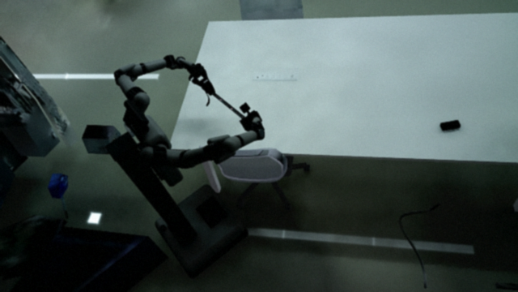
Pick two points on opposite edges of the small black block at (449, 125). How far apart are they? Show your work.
True size ≈ 10.6 cm
Edge pixels: (440, 127), (459, 123)
Size in pixels = √((459 − 440)² + (127 − 123)²) = 19 px
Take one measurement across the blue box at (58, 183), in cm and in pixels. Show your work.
True size ≈ 15.2 cm
Edge pixels: (54, 197), (62, 173)
Size in pixels = √((62 − 54)² + (197 − 173)²) = 25 px
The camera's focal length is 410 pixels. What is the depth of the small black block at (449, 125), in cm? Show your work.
Distance = focal length × true size / size in pixels = 410 × 10.6 / 19 = 228.7 cm
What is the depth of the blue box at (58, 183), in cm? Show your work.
Distance = focal length × true size / size in pixels = 410 × 15.2 / 25 = 249.3 cm
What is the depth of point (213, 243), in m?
2.687
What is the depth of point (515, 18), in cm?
269.5
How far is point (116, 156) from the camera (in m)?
1.898
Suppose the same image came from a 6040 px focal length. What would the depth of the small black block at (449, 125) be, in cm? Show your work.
Distance = focal length × true size / size in pixels = 6040 × 10.6 / 19 = 3369.7 cm
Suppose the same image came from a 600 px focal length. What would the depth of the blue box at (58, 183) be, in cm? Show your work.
Distance = focal length × true size / size in pixels = 600 × 15.2 / 25 = 364.8 cm
